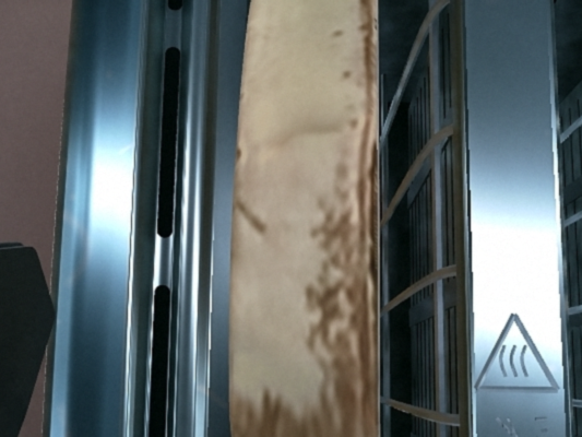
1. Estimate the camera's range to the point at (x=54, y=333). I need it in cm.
~13.9 centimeters
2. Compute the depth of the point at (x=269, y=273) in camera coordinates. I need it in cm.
~10.4 centimeters
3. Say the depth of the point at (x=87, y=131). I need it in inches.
~5.6 inches
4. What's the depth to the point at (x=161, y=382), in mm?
~136 millimeters
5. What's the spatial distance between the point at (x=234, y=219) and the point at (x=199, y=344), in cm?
~3.5 centimeters
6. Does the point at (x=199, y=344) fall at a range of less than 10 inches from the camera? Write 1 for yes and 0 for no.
1
